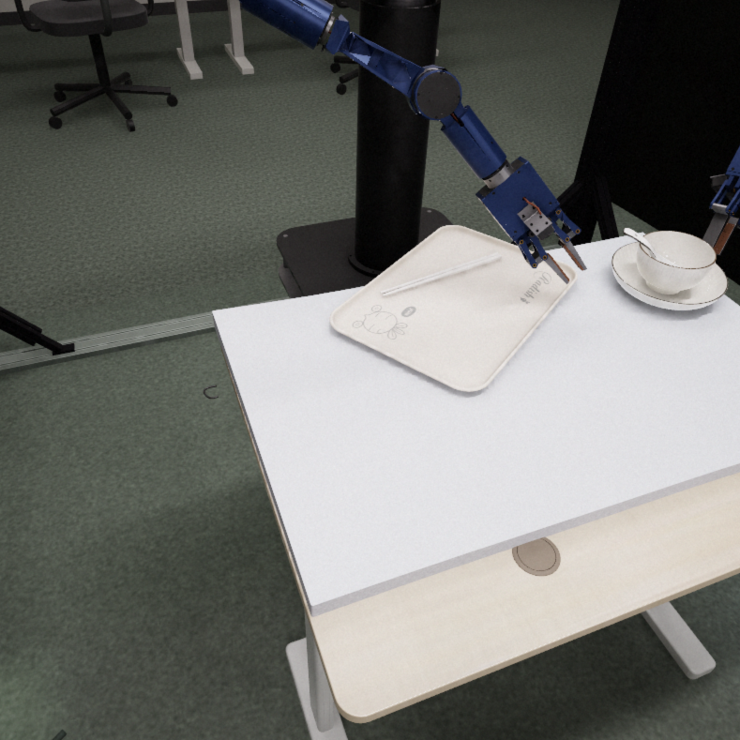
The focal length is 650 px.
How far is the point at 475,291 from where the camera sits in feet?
3.467

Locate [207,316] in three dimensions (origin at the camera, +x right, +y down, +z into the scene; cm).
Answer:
(-51.2, -16.9, 204.6)

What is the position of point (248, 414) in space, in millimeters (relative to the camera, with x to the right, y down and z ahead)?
(-157, 57, 840)

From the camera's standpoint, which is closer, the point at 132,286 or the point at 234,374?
the point at 234,374

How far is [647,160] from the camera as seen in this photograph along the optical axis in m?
2.514

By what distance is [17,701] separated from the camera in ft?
3.964

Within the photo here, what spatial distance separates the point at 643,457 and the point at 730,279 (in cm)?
182.9

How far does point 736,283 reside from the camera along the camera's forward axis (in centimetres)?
230.9

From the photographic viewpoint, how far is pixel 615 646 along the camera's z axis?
1.328m

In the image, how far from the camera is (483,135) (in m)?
0.873

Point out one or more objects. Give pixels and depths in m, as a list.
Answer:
- off-white bowl [693, 249]: 1.067 m

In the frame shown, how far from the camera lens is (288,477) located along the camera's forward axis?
2.523ft

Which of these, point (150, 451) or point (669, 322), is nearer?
point (669, 322)

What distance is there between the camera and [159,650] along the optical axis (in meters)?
1.287

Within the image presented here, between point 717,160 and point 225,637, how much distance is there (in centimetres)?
215.7

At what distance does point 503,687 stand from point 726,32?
6.866ft

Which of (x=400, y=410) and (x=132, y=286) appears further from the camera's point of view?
(x=132, y=286)

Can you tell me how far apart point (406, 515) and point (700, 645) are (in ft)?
3.001
